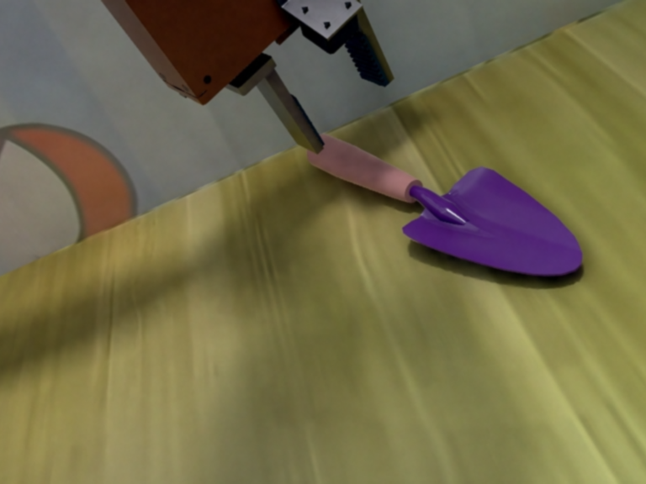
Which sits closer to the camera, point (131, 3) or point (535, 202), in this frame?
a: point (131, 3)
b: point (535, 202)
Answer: a
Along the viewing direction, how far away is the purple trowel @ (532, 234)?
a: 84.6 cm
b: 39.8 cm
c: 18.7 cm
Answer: b
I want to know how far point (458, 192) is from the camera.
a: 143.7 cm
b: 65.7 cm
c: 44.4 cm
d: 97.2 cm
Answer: c
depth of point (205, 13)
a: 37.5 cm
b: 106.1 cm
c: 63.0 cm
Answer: a
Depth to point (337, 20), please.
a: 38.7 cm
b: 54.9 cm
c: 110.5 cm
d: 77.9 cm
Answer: a
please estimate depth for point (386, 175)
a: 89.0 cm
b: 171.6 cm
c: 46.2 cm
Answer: c
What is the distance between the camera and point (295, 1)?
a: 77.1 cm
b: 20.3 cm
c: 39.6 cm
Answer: c
